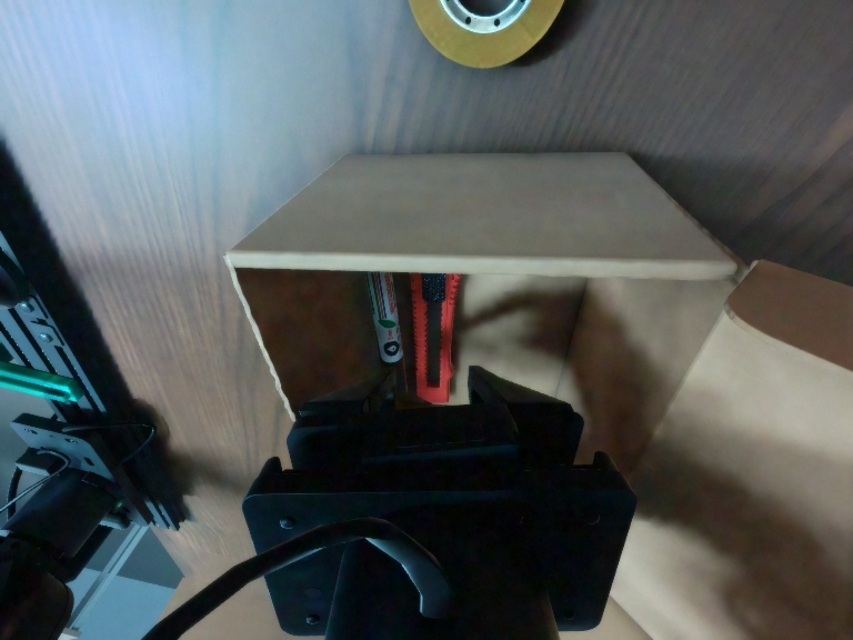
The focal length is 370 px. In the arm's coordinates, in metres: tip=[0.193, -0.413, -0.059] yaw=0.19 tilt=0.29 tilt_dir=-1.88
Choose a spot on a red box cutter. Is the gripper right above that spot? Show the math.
Red box cutter: pixel (429, 332)
Spot straight below the gripper: (440, 328)
Error right in the image ~ -0.007 m
Error up in the image ~ -0.005 m
Image right, in the arm's axes = (cos(yaw), sin(yaw)) = (cos(0.19), sin(0.19)) = (0.982, 0.189)
Image up, in the arm's axes = (-sin(yaw), cos(yaw)) = (-0.189, 0.982)
Move = error right * image right + error up * image up = -0.007 * (0.982, 0.189) + (-0.005) * (-0.189, 0.982) = (-0.006, -0.006) m
Target = tip + move = (0.193, -0.413) + (-0.006, -0.006) = (0.187, -0.419) m
Distance to move = sqrt((-0.006)**2 + (-0.006)**2) = 0.008 m
Lined up (within 0.02 m)? 0.008 < 0.02, so yes
